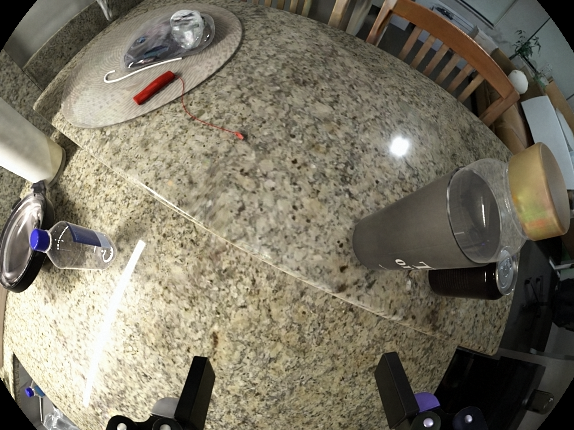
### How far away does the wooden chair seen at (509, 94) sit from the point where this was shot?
The camera is 35.2 centimetres from the wooden chair seen at (509, 94).

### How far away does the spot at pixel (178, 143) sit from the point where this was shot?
The camera is 27.7 centimetres from the spot at pixel (178, 143).

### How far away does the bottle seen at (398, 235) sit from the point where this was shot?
The camera is 16.8 centimetres from the bottle seen at (398, 235).

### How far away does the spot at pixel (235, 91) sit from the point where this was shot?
The camera is 30.6 centimetres from the spot at pixel (235, 91).

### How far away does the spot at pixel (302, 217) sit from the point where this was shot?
The camera is 27.3 centimetres from the spot at pixel (302, 217).

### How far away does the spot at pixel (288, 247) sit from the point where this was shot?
The camera is 26.3 centimetres from the spot at pixel (288, 247).

